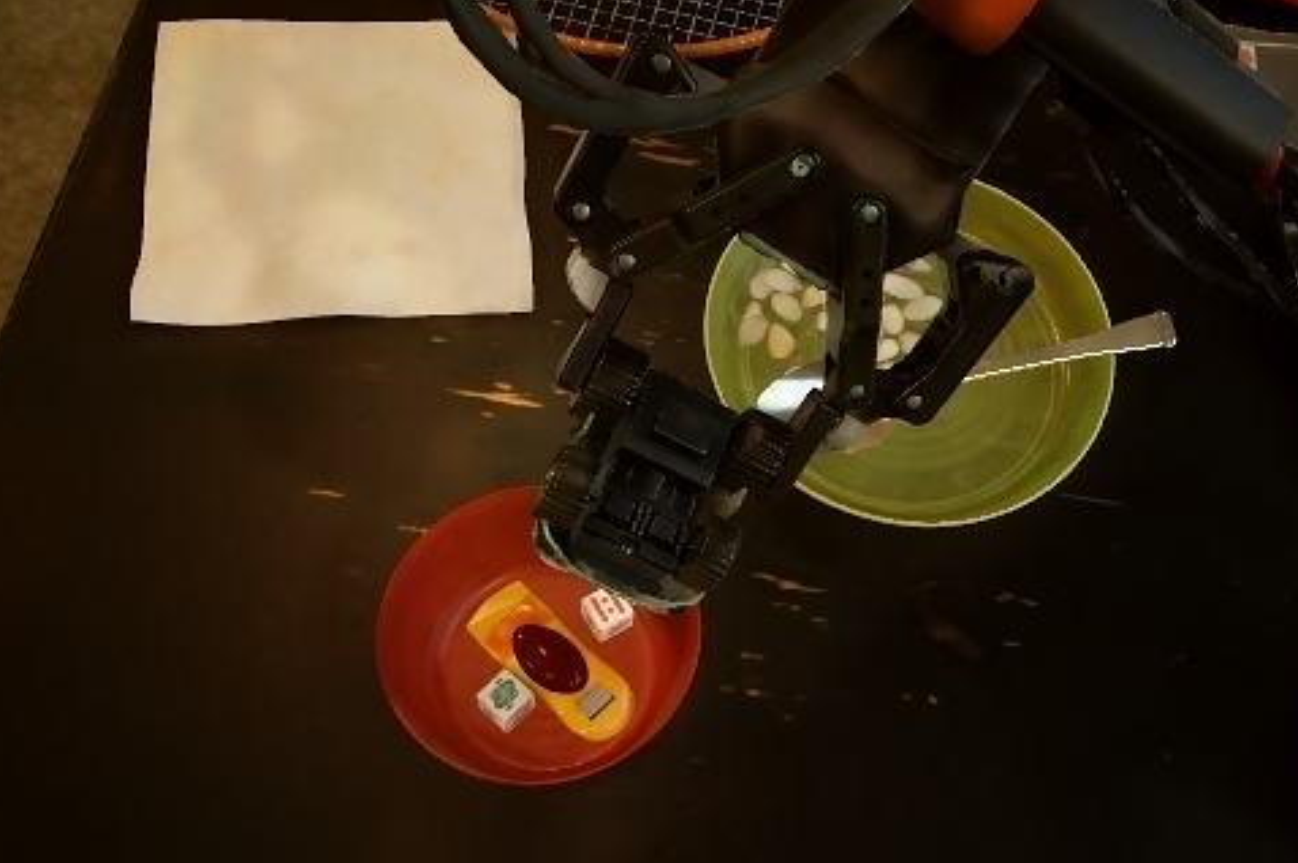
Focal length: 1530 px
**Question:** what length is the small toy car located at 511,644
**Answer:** 74 millimeters.

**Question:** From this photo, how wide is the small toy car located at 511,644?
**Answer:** 27 millimeters.

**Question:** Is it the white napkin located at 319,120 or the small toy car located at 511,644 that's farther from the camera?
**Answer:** The white napkin.

